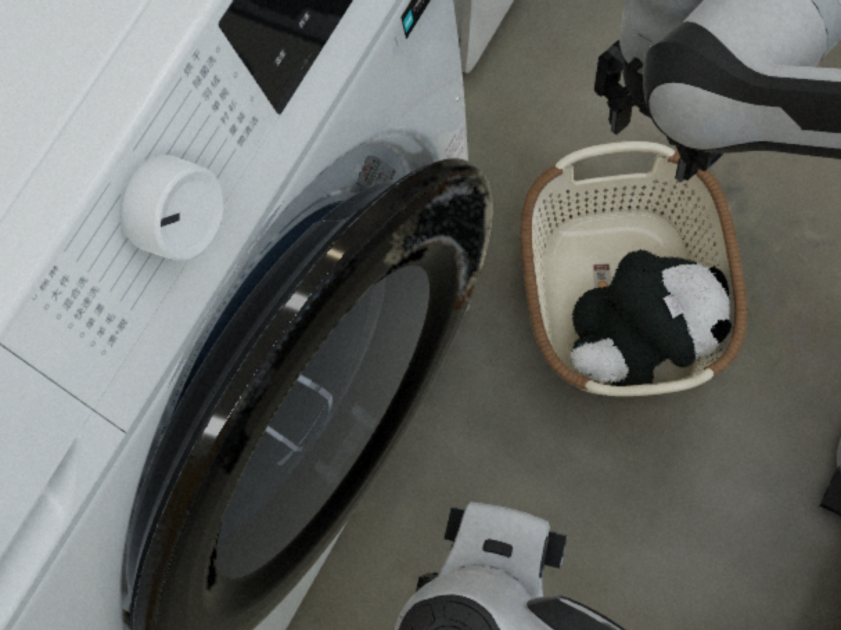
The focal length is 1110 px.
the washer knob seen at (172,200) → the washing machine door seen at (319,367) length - 241 millimeters.
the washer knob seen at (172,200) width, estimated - 58 millimeters.
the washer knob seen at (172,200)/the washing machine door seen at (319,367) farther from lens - The washing machine door.
